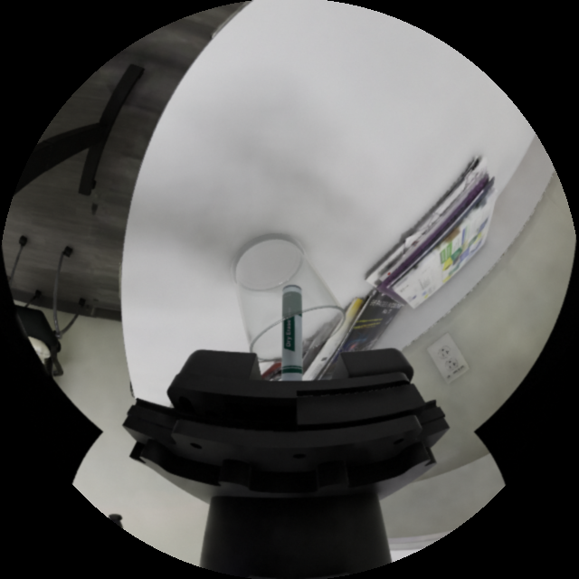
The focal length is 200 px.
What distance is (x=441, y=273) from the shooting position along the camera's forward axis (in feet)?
1.037

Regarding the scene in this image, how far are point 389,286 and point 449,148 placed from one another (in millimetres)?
222

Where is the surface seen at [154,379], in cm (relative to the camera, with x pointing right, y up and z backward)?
(-28.4, -18.9, -32.6)

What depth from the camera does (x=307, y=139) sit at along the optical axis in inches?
4.76

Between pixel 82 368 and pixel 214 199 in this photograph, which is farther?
pixel 82 368

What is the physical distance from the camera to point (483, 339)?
31.6 centimetres

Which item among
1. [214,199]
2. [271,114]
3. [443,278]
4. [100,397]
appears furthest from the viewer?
[100,397]

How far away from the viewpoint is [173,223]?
0.439 feet

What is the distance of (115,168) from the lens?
55.2 cm

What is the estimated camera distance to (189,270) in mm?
175

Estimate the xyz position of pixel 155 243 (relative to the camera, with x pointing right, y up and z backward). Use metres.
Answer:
(-0.112, 0.038, -0.139)

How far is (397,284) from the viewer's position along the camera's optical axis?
27.8 cm

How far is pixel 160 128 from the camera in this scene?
3.07 inches

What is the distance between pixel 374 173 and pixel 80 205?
49.39 inches

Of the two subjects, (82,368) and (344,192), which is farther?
(82,368)

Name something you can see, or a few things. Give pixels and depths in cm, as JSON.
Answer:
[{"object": "magazine", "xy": [462, 218], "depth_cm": 21.3}, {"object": "thin book", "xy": [439, 260], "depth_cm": 25.9}, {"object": "clear glass cup", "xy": [259, 269], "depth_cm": 15.2}]

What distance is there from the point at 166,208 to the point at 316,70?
149mm

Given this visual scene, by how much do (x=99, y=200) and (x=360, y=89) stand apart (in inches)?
45.70
